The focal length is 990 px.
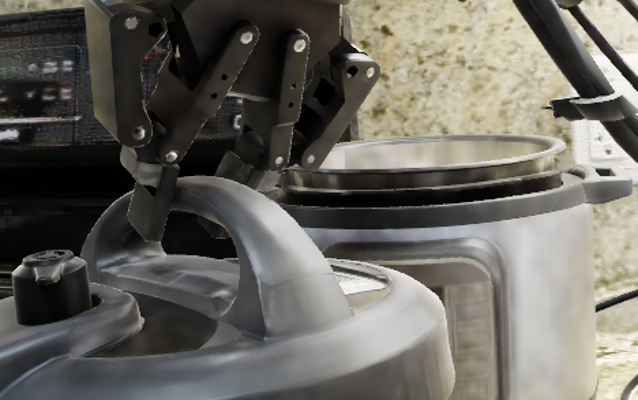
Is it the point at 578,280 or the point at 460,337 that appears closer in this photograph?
the point at 460,337

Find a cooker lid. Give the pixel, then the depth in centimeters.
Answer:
[199, 395], 34.3 centimeters

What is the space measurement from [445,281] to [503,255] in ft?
0.139

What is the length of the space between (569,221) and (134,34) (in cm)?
33.3

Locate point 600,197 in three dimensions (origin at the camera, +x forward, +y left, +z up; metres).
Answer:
(0.632, -0.183, 0.002)

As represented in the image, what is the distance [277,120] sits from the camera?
42.5 centimetres

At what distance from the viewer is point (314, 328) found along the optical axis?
372mm

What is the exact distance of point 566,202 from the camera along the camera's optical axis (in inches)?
23.70

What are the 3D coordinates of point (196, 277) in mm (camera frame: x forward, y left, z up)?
(421, 52, -33)

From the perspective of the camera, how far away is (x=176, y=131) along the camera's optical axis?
0.404 m

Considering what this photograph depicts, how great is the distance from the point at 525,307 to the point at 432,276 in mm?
70

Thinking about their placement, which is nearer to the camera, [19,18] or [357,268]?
[357,268]

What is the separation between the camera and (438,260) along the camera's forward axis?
562 mm

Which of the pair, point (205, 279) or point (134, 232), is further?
point (134, 232)

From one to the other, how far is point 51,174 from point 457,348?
0.635 meters

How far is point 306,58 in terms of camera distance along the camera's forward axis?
41.6 cm

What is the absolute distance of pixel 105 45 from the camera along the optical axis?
0.375 meters

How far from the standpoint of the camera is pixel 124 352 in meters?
0.375
